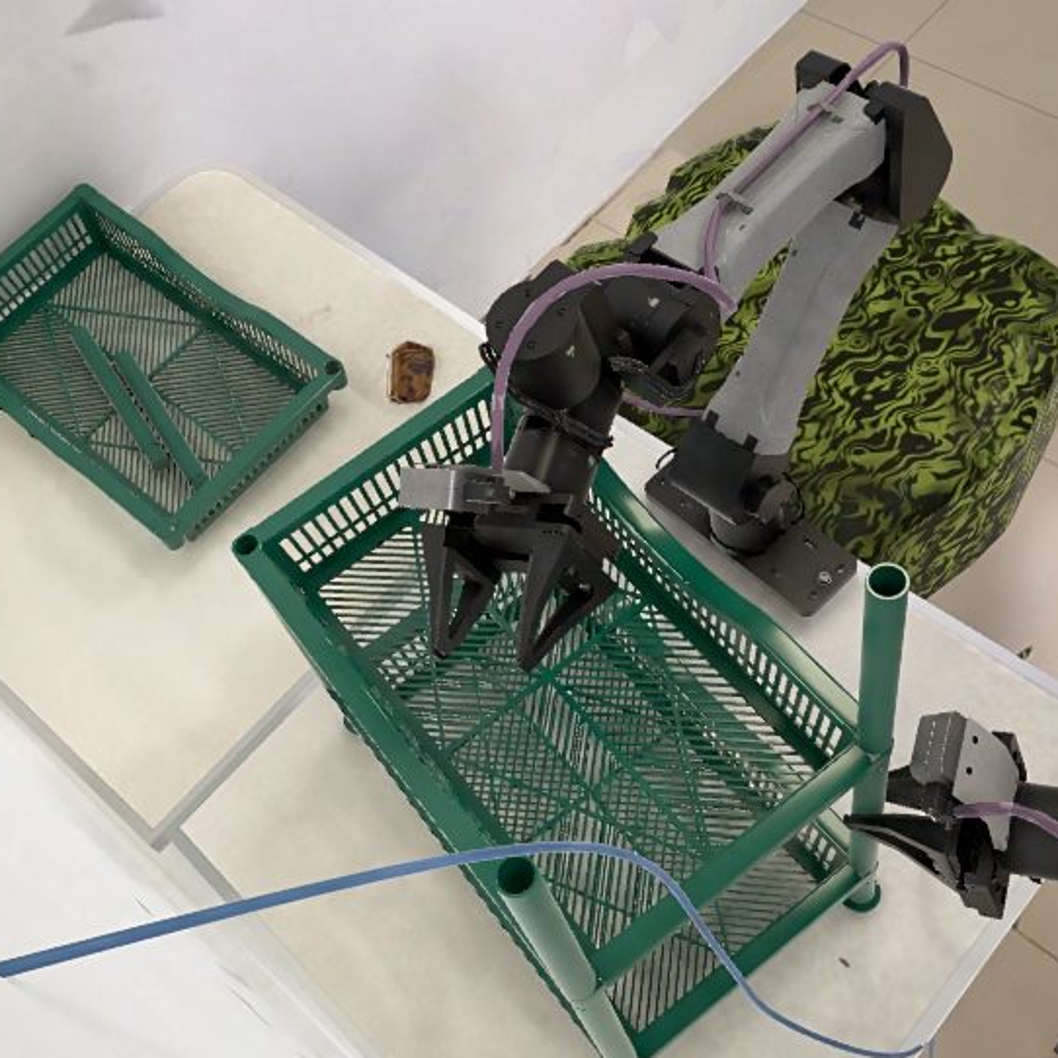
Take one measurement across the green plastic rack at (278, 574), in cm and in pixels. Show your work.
True span ≈ 25.1 cm
Opposite edges: (439, 843), (706, 567)
Apparent span = √((706 − 439)² + (843 − 567)²) = 384 px
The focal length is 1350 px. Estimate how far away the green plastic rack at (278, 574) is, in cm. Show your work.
Distance from the camera = focal length × true span ÷ apparent span = 1350 × 25.1 ÷ 384 = 88.2 cm
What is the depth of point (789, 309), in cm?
101.7
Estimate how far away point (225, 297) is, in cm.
138.8
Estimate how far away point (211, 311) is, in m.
1.414
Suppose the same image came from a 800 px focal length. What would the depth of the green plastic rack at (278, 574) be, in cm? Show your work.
Distance from the camera = focal length × true span ÷ apparent span = 800 × 25.1 ÷ 384 = 52.3 cm
